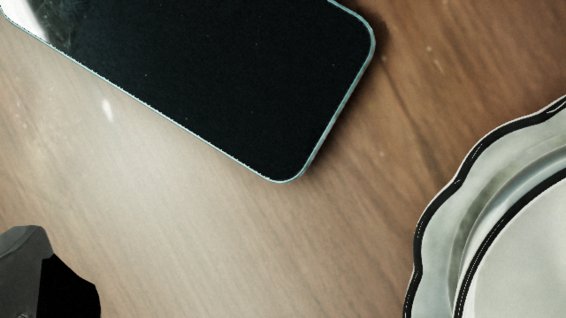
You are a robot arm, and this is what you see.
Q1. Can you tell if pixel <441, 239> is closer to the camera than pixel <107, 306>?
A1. Yes

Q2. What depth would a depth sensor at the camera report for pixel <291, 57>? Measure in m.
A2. Roughly 0.239 meters

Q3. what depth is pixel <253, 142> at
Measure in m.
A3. Roughly 0.246 meters

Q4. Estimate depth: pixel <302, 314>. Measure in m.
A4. Roughly 0.265 meters

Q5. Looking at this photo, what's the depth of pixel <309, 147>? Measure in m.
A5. Roughly 0.241 meters

